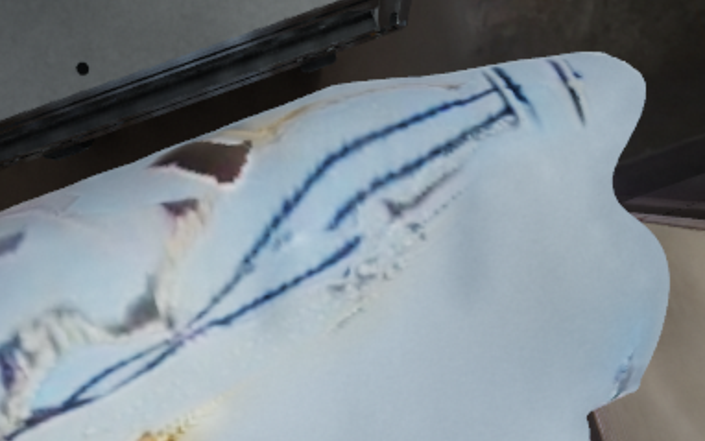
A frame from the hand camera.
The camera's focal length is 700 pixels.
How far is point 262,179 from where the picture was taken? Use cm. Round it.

17 centimetres or so.

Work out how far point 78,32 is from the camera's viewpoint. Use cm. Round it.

I'd say 53 centimetres.

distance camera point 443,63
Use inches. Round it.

Depth: 37 inches.

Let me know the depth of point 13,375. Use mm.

About 164 millimetres from the camera.

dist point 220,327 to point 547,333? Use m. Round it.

I'd say 0.08 metres.

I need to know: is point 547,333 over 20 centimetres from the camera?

No.

